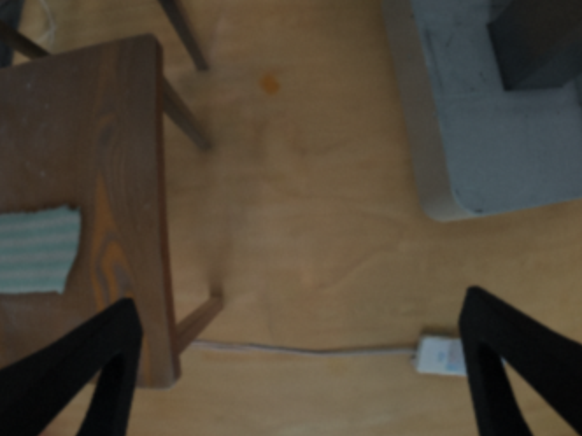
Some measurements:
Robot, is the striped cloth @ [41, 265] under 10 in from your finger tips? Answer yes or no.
no
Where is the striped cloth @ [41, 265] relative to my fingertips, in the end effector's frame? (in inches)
left 11 in, then down 7 in, then forward 10 in
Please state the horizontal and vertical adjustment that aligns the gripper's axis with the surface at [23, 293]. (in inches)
left 12 in, then down 9 in
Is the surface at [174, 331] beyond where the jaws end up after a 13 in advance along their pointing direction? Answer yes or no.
no
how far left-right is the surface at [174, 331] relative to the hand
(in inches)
left 5 in
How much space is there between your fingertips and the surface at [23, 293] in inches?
17 in
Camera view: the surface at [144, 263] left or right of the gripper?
left
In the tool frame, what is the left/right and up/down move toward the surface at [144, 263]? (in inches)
left 6 in, then down 7 in
